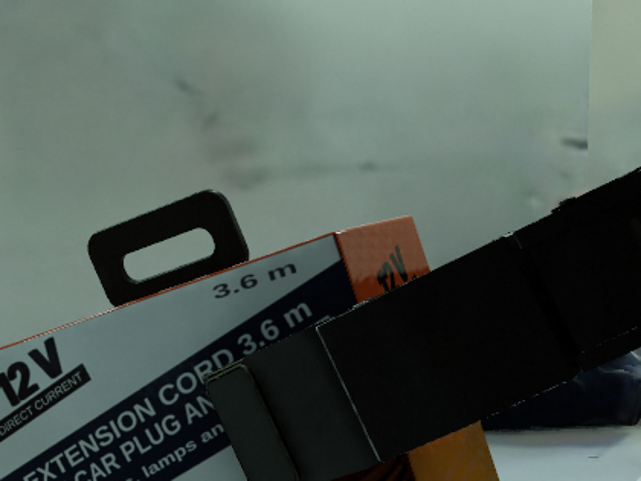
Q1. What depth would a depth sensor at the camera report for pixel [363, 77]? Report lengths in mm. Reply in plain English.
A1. Pixel [363, 77] sits about 742 millimeters away.

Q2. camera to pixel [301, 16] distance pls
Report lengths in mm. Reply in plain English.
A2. Roughly 715 millimeters.

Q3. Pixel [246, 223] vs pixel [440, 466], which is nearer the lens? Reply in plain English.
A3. Pixel [440, 466] is closest.

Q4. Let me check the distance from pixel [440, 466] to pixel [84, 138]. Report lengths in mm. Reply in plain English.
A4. I'd say 495 millimeters.

